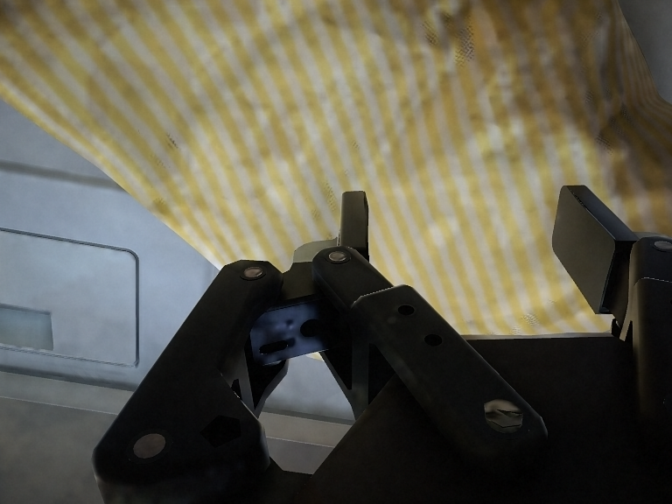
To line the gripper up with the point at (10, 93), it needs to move 140 millimetres left.
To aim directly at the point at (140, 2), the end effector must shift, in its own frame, up.
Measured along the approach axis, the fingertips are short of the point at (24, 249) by 107 millimetres.
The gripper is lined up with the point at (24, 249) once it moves 214 millimetres left and 75 millimetres down.
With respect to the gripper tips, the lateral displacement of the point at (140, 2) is 97 millimetres left.
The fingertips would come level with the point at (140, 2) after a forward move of 25 millimetres.
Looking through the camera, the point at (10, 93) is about 171 millimetres away.
